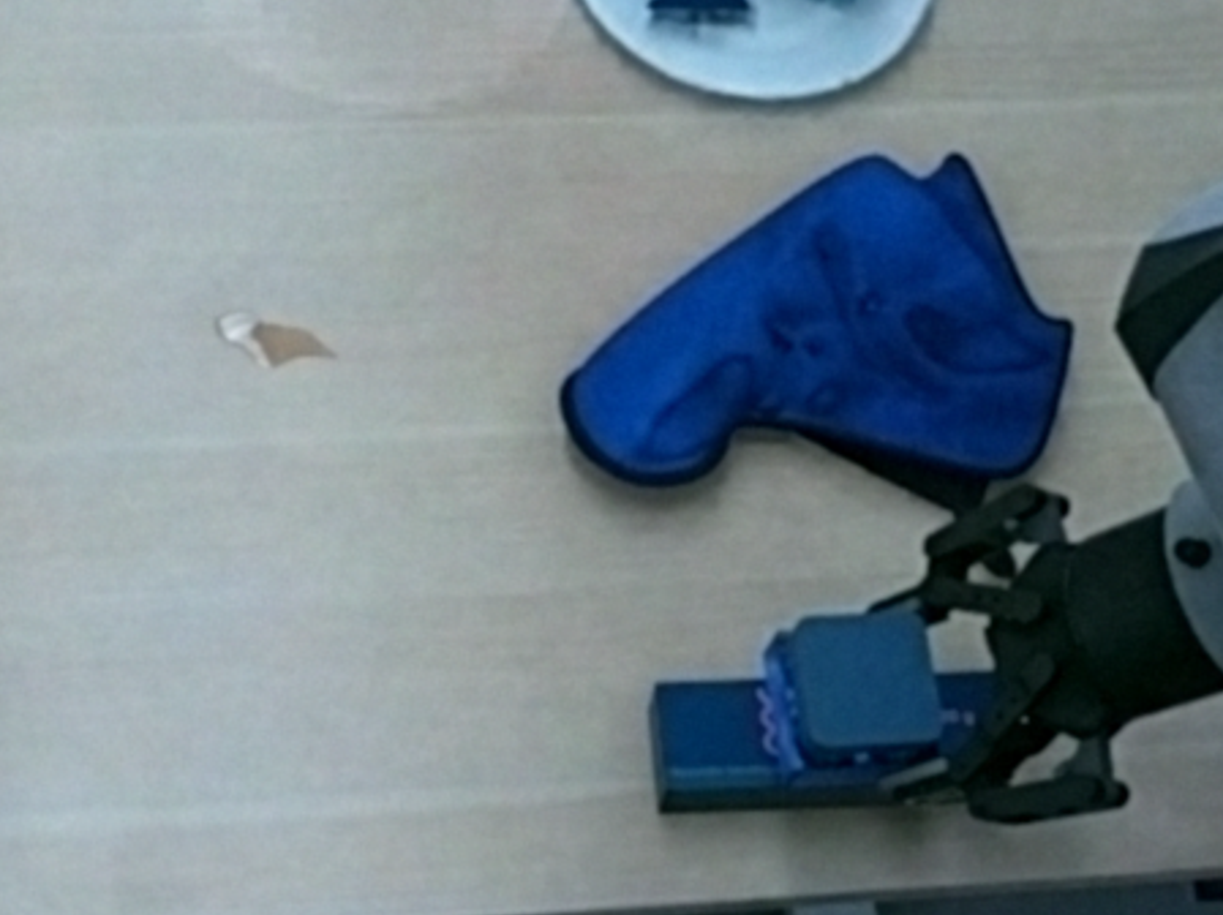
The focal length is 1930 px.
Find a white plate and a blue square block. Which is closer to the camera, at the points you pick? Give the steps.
White plate: pixel (804, 44), depth ≈ 105.8 cm
Blue square block: pixel (840, 709), depth ≈ 81.6 cm
Depths: 81.6 < 105.8
Answer: blue square block
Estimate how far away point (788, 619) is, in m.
0.94
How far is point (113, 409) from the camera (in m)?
0.96
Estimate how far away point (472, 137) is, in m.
1.03
